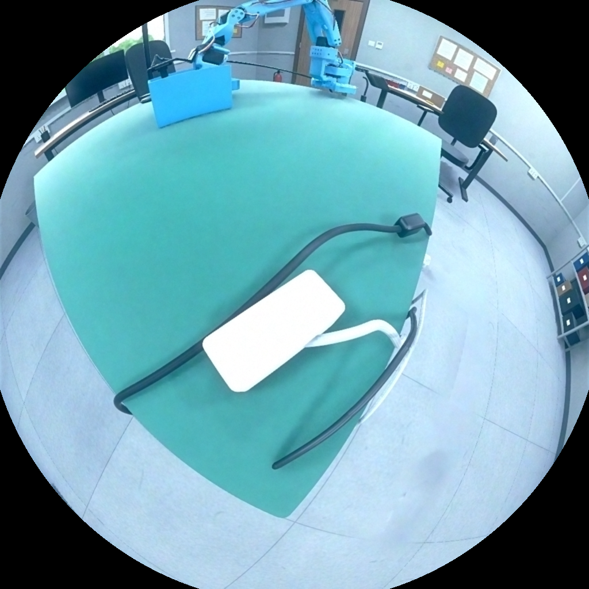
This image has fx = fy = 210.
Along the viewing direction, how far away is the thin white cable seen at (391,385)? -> 8.3 cm
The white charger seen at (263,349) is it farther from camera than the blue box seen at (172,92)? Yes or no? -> no
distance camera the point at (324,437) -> 6.7 cm
